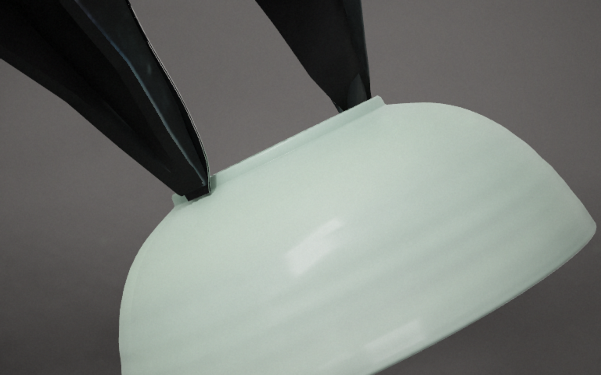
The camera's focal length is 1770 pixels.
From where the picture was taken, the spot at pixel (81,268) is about 0.72 m away.
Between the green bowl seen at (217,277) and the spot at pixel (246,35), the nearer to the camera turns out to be the green bowl seen at (217,277).
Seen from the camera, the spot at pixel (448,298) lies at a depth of 0.41 m.
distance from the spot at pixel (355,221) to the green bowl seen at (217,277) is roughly 0.04 m
